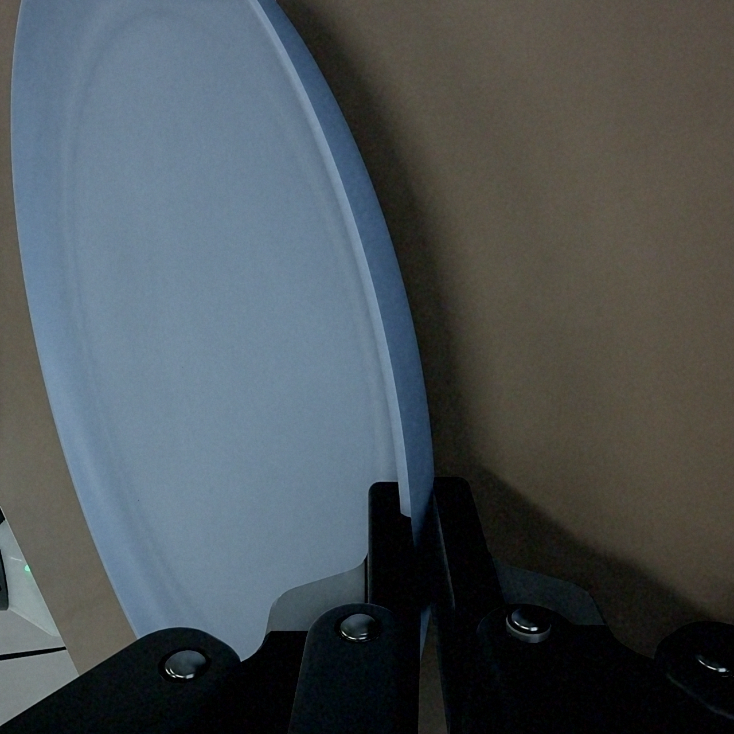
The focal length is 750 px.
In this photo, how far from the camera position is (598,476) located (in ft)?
0.37

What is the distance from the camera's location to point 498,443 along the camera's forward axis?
0.13 metres

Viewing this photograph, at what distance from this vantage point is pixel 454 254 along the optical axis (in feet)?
0.43

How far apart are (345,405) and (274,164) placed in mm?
50

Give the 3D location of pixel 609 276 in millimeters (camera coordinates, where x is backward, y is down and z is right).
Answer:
(-105, -13, 34)

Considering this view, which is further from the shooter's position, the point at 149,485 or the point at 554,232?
the point at 149,485

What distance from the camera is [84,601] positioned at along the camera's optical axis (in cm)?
46.3

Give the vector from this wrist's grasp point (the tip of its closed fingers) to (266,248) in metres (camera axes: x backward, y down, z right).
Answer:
(-0.028, -0.054, -0.030)

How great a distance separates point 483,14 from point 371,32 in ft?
0.10

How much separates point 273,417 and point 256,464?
19 mm

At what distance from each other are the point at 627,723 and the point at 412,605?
27mm

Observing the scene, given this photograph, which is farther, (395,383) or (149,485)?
(149,485)

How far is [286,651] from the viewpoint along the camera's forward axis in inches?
3.49

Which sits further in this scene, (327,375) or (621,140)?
(327,375)

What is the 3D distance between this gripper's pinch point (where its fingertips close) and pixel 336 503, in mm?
31

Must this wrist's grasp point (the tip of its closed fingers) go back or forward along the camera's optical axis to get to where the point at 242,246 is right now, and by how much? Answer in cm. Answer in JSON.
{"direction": "forward", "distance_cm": 3.7}

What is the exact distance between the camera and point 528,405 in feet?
0.40

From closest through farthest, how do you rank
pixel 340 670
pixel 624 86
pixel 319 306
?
pixel 340 670, pixel 624 86, pixel 319 306

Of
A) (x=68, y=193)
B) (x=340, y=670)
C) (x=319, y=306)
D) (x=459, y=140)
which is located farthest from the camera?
(x=68, y=193)

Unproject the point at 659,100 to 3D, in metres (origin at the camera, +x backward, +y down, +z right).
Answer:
(-0.094, -0.034, 0.037)

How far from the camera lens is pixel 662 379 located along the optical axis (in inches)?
3.98

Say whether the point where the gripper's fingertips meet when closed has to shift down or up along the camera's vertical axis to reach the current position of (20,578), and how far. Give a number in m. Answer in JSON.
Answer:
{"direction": "down", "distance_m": 0.220}

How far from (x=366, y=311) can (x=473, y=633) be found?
0.196 feet

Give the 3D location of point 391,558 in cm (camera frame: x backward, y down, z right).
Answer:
(-10.2, 2.6, 0.3)

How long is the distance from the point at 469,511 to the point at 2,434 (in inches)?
23.93

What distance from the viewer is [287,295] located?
156 mm

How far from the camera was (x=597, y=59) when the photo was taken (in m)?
0.10
